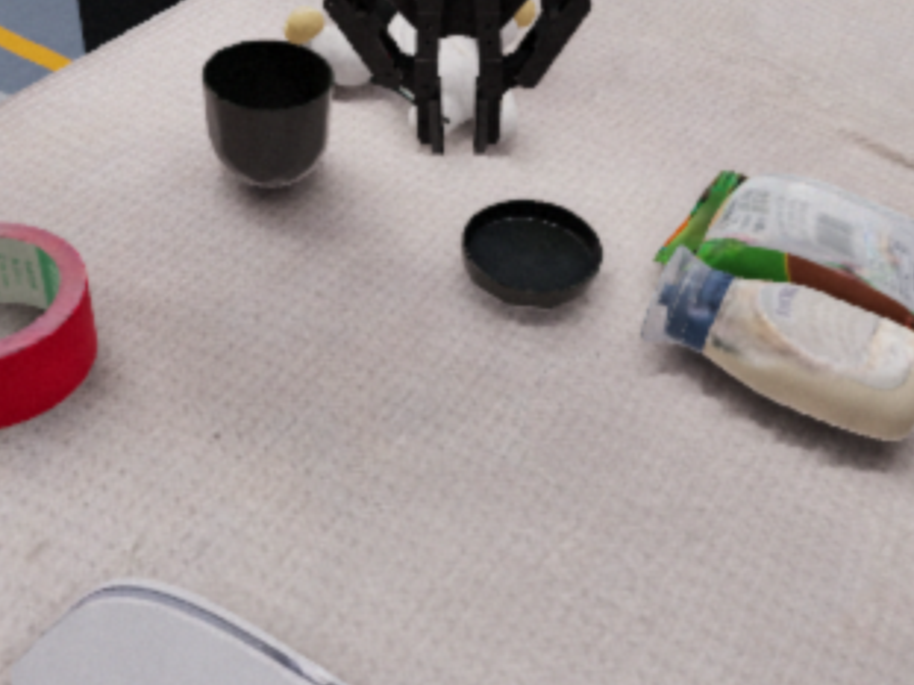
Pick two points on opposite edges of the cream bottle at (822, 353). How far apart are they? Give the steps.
Physical size ≈ 6.2 cm
Edge pixels: (799, 411), (843, 303)
Size in the image = √((843 − 799)² + (411 − 303)²) = 117 px
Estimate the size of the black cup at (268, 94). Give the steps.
Physical size ≈ 9.3 cm
Edge pixels: (268, 38), (268, 185)
Size in the image = 185 − 38 = 147 px
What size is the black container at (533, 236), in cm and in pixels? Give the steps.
Physical size ≈ 8.2 cm
Edge pixels: (462, 255), (602, 255)
Size in the image = 602 − 462 = 140 px
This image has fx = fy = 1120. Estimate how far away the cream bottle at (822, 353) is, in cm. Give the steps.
Depth = focal length × physical size / size in the image = 1120 × 6.2 / 117 = 59.4 cm
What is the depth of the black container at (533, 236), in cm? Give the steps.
Depth = focal length × physical size / size in the image = 1120 × 8.2 / 140 = 65.6 cm
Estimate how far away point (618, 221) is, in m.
0.702
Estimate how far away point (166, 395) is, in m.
0.552
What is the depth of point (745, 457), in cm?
56.9
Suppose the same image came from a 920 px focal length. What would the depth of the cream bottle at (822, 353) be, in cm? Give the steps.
Depth = focal length × physical size / size in the image = 920 × 6.2 / 117 = 48.8 cm
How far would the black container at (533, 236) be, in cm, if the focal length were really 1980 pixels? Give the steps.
Depth = focal length × physical size / size in the image = 1980 × 8.2 / 140 = 116.0 cm
